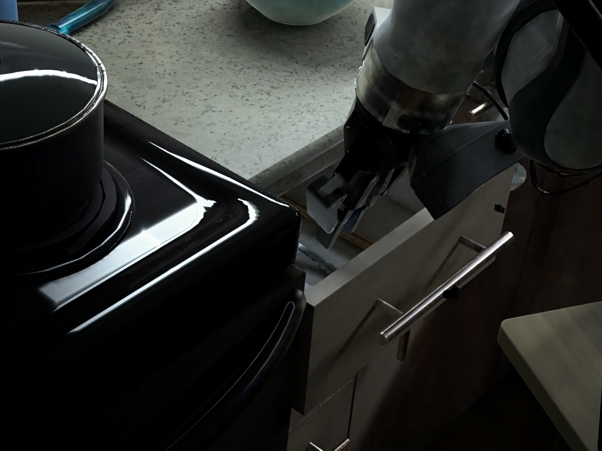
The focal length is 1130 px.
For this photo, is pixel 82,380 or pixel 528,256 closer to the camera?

Pixel 82,380

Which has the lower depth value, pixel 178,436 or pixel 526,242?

Pixel 178,436

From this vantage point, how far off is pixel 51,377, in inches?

Approximately 28.1 in

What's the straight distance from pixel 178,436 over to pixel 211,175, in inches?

Approximately 8.9 in

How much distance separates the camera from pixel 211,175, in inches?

Approximately 35.5 in

